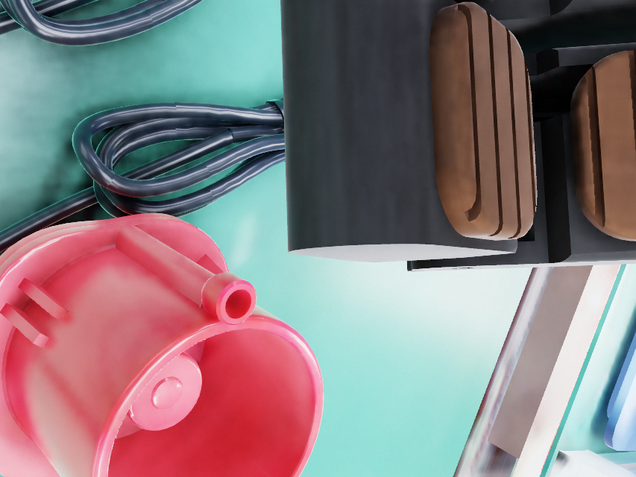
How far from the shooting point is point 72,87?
5.89 inches

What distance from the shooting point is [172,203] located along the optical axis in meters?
0.155

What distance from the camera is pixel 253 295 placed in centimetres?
10.9

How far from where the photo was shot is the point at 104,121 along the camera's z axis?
15.0 centimetres

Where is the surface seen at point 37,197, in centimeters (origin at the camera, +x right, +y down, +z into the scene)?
(-6.2, -0.9, 15.1)

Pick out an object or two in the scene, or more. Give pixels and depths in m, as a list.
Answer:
- black cable (174, 122): 0.162 m

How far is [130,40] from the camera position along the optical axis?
155 millimetres

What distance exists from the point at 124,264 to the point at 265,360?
1.30 inches

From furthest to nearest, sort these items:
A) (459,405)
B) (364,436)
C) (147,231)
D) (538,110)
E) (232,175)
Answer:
(459,405) > (364,436) > (232,175) > (147,231) > (538,110)

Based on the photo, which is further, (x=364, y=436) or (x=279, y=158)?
(x=364, y=436)

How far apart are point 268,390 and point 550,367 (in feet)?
0.609

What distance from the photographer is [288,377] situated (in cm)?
13.1

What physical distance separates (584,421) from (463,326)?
68 mm

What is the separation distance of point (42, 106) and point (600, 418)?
25.3 cm

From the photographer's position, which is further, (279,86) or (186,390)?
(279,86)

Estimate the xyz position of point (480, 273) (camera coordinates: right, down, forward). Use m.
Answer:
(0.062, 0.013, 0.268)

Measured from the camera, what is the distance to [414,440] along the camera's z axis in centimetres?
26.9

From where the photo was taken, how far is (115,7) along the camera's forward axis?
151mm
